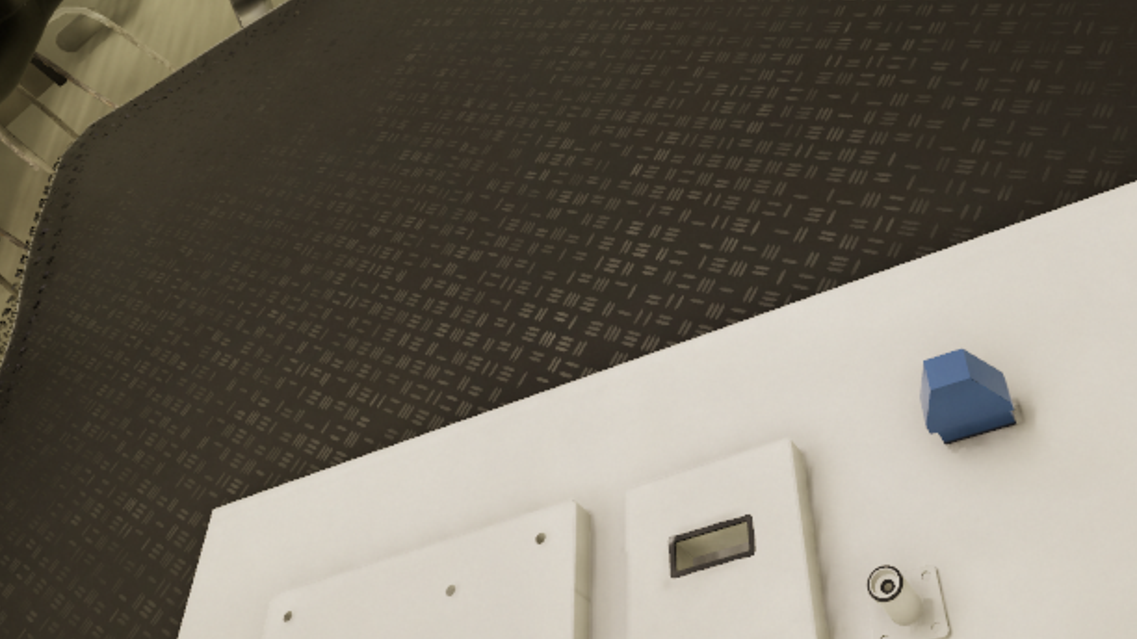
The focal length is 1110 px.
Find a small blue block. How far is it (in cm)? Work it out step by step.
Location: (961, 381)
Endpoints: (921, 406), (1006, 381)
Size in the image = sqrt((1006 - 921)^2 + (406 - 381)^2) = 89 px
Actual size ≈ 2.1 cm
Depth = focal length * actual size / size in the image = 1110 * 2.1 / 89 = 26.2 cm
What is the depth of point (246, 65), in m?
0.645
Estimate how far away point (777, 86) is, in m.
0.407
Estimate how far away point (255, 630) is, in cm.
35.0
